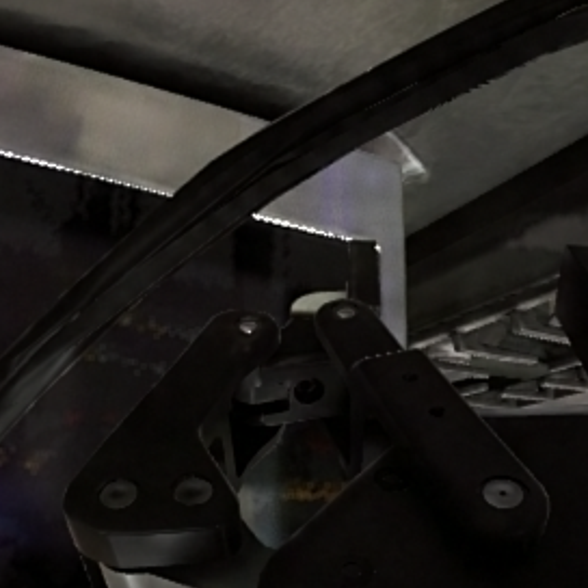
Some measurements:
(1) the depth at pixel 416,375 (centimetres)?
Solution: 9.6
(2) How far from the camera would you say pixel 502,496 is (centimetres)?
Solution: 7.2
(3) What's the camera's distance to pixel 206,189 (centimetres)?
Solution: 7.3
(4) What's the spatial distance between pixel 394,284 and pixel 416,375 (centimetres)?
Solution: 23.6
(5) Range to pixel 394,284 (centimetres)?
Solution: 32.9
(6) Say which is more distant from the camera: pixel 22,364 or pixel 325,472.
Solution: pixel 325,472
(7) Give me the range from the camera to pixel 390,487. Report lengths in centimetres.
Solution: 8.2
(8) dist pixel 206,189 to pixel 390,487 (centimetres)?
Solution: 4.5
